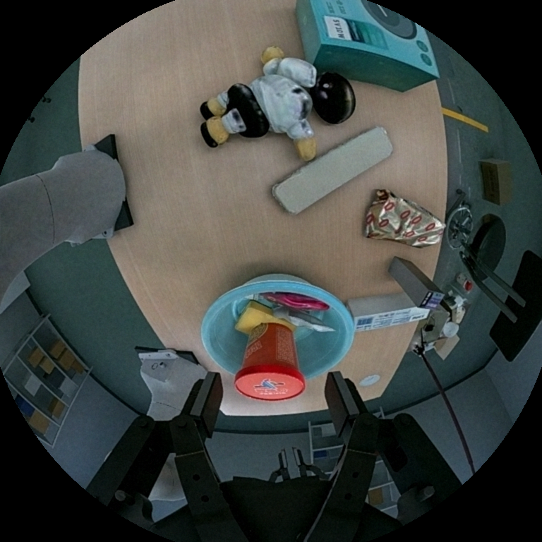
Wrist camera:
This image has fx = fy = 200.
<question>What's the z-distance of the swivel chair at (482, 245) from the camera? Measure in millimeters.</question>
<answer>434 mm</answer>
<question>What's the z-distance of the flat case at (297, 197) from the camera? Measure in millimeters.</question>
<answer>247 mm</answer>
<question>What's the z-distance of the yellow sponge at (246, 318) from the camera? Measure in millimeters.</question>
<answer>344 mm</answer>
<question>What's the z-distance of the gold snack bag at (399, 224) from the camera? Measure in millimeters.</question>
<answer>250 mm</answer>
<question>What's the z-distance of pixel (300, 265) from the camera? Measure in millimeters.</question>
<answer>320 mm</answer>
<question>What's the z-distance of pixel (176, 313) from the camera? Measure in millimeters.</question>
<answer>384 mm</answer>
